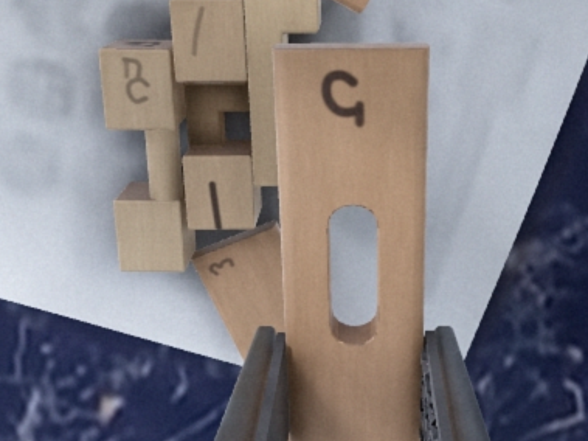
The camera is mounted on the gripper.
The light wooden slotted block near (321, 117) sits 0.161 m from the camera.
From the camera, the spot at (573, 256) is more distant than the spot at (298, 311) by 0.095 m.
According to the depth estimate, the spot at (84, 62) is 0.258 m from the camera.
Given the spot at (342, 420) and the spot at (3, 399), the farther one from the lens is the spot at (3, 399).
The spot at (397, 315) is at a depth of 0.173 m.
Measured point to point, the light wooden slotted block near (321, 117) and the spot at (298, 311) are 0.041 m apart.
